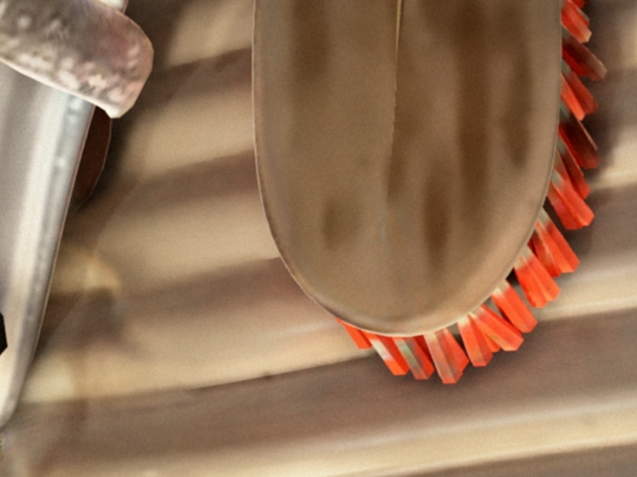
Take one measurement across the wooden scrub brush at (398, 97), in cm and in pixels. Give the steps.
Real span ≈ 7.2 cm
Edges: (252, 97), (592, 97)
Apparent span = 592 - 252 = 340 px
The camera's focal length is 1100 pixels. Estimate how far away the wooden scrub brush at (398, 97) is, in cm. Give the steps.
Depth = focal length · real span / apparent span = 1100 · 7.2 / 340 = 23.3 cm
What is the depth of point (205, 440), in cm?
24.5
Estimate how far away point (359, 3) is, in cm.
21.5
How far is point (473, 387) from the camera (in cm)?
23.4
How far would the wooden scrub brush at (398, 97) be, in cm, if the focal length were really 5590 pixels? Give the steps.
Depth = focal length · real span / apparent span = 5590 · 7.2 / 340 = 118.4 cm
